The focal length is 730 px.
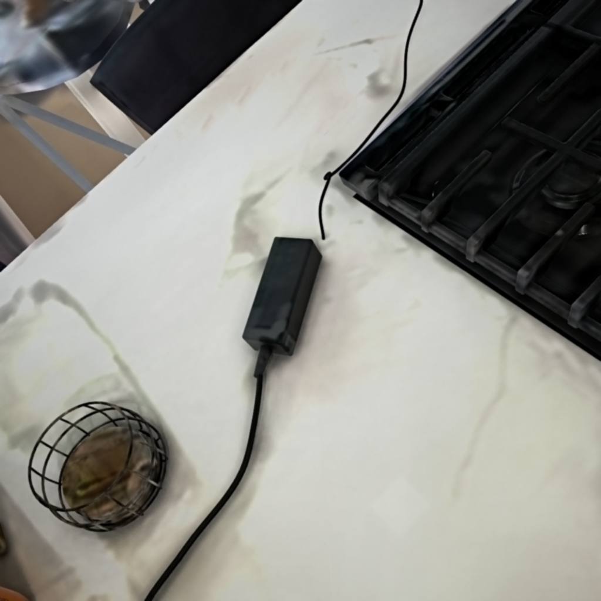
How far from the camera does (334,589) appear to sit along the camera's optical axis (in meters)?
0.594

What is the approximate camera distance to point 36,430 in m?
0.804

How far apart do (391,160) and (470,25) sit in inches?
9.18

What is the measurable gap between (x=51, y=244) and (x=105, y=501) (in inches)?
15.79

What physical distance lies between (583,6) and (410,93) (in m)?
0.201

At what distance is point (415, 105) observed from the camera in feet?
2.631

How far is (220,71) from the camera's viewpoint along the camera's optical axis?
120.3cm

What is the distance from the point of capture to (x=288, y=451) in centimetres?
67.4

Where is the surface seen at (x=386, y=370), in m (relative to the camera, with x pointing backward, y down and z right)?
(-0.679, 0.064, 0.080)

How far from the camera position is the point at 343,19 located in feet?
3.198

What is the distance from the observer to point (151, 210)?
3.022 feet

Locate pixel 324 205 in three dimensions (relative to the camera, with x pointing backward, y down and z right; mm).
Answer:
(-814, -105, 27)

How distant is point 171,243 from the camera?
87.6 centimetres

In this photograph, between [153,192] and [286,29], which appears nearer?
[153,192]

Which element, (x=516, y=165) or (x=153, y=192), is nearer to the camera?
(x=516, y=165)

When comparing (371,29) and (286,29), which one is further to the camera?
(286,29)

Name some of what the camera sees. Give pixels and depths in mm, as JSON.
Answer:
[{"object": "round wire holder", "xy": [120, 409], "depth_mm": 696}, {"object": "black power adapter", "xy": [279, 307], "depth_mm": 723}, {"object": "cast iron grate", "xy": [397, 187], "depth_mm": 757}]

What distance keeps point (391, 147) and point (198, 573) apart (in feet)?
1.556
